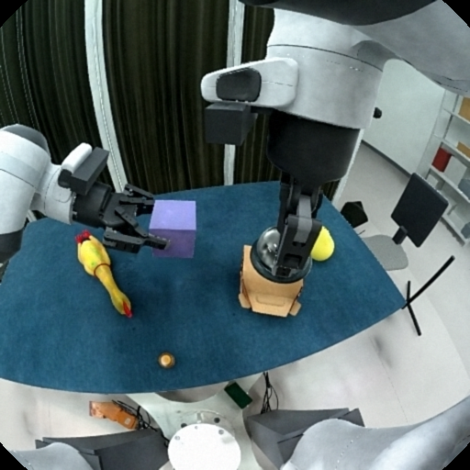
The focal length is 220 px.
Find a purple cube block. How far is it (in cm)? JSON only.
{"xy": [173, 228], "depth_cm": 31.7}
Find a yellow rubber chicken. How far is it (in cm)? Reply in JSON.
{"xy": [98, 257], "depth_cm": 45.4}
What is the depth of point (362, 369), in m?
0.908
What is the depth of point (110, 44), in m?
0.439
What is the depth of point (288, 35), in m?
0.088
